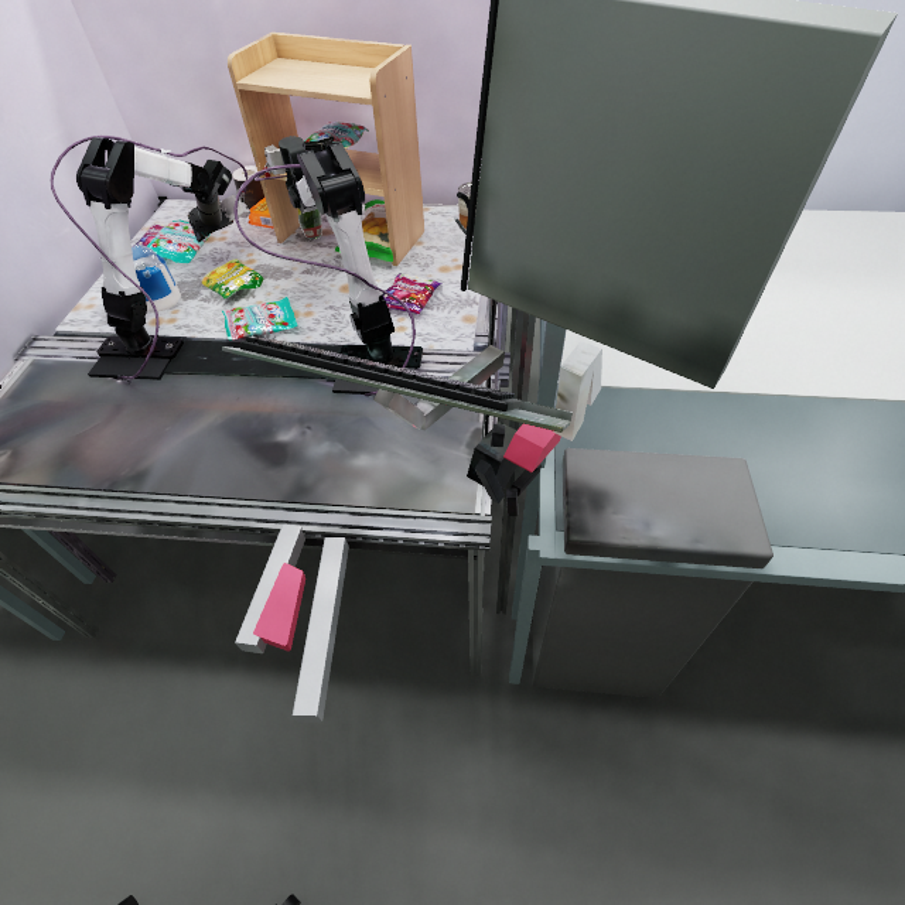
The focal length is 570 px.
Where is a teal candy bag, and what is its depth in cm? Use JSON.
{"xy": [344, 133], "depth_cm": 149.6}
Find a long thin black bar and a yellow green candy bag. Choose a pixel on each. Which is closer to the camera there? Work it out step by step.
Long thin black bar: at (348, 364), depth ≈ 72.2 cm
Yellow green candy bag: at (232, 270), depth ≈ 159.8 cm
Comparison: 72.2 < 159.8
Answer: long thin black bar
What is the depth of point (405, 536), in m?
1.065
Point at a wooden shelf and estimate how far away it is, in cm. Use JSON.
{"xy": [390, 174], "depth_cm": 145.2}
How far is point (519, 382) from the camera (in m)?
1.010
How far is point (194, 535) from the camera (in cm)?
116.6
